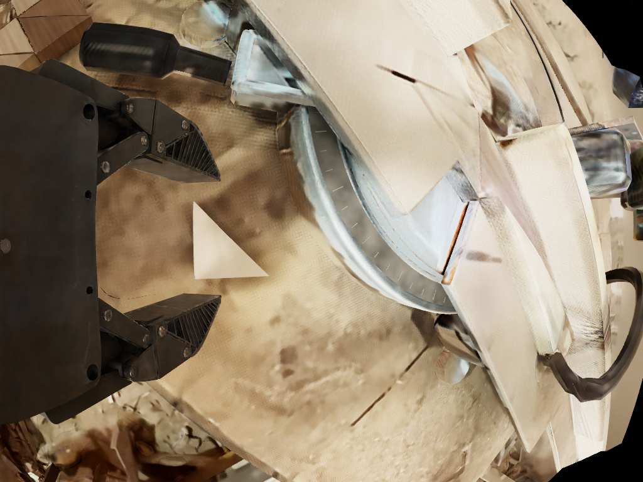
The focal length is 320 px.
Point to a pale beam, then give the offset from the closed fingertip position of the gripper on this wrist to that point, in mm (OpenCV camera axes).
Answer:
(546, 324), offset (278, 78, 50)

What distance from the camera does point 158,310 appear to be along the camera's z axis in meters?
0.138

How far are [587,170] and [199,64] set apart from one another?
0.367m

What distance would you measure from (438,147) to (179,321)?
0.189m

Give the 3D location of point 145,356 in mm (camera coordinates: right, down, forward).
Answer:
(-68, 45, 108)

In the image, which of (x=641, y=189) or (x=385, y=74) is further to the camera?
(x=641, y=189)

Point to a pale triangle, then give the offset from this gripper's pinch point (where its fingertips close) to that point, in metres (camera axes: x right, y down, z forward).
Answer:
(231, 259), offset (0.012, 0.014, 0.013)

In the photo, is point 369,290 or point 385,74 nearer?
point 385,74

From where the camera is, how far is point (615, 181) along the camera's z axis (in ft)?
0.749

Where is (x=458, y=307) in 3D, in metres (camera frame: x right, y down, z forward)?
(0.102, 0.050, 0.225)

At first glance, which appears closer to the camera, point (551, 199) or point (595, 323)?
point (551, 199)

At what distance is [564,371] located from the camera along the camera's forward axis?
0.236 m

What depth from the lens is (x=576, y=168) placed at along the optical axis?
19.5 cm

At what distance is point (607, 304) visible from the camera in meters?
0.244

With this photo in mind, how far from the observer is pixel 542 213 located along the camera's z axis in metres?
0.239

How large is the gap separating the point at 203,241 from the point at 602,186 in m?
0.381

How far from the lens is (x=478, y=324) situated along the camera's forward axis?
230 millimetres

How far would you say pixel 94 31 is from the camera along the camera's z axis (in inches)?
5.24

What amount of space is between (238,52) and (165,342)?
16.9 centimetres
